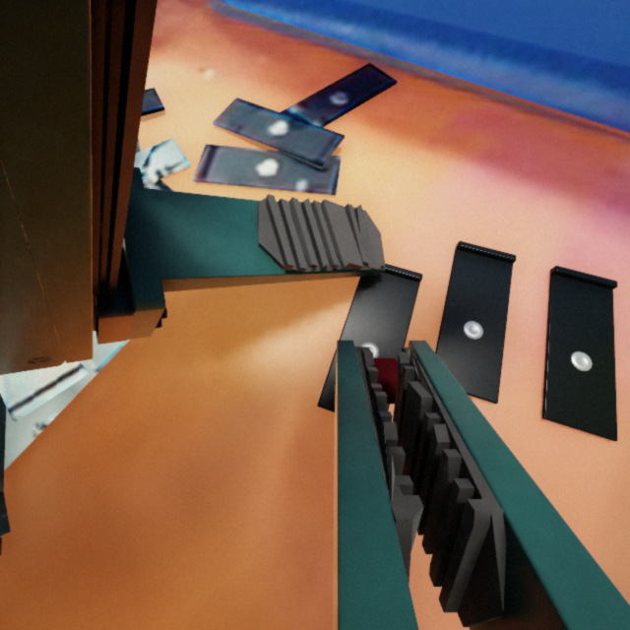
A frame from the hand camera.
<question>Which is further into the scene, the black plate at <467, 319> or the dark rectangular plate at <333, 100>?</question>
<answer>The dark rectangular plate</answer>
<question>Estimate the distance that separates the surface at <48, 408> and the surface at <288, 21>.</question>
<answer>22.8 cm</answer>
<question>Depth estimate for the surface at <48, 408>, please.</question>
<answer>10.5 cm</answer>
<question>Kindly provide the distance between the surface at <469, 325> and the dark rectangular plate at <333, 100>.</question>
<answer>12.9 cm</answer>
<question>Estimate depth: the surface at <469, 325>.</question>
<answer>11.5 cm</answer>
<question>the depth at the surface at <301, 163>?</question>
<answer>14.7 cm</answer>
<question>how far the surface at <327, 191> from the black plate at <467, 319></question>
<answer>7.7 cm</answer>
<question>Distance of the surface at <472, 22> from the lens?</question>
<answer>15.6 cm</answer>
